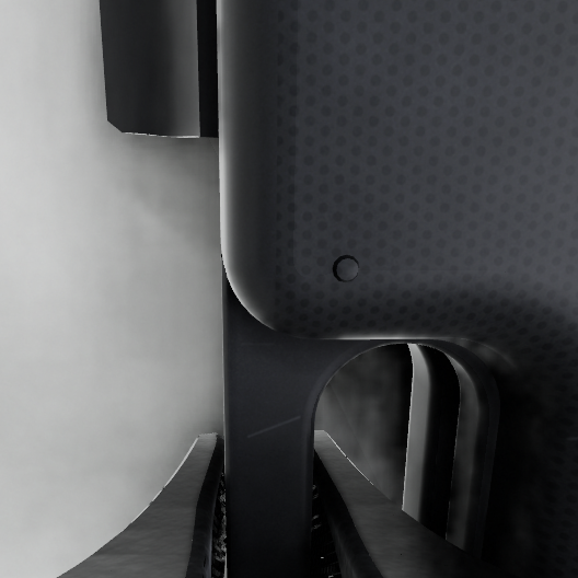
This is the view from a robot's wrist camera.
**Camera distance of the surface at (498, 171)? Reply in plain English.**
The surface at (498, 171) sits about 6.6 cm away.

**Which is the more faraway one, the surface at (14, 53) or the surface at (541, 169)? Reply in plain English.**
My answer is the surface at (14, 53).

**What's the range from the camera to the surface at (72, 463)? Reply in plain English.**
I'd say 12.5 cm.

